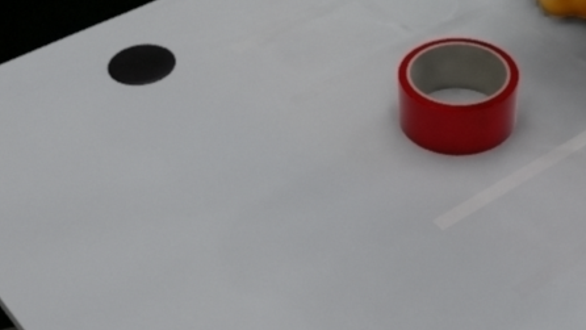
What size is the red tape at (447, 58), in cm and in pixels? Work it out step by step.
Actual size ≈ 9.3 cm
Opposite edges: (398, 97), (517, 97)
Size in the image = 517 − 398 = 119 px
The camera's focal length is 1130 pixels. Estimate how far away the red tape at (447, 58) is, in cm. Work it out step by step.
Distance = focal length × actual size / size in the image = 1130 × 9.3 / 119 = 88.3 cm
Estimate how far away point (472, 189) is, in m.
0.854
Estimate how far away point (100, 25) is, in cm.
101.4
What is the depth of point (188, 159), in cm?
88.1
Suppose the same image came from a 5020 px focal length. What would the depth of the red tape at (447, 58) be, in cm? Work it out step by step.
Distance = focal length × actual size / size in the image = 5020 × 9.3 / 119 = 392.3 cm
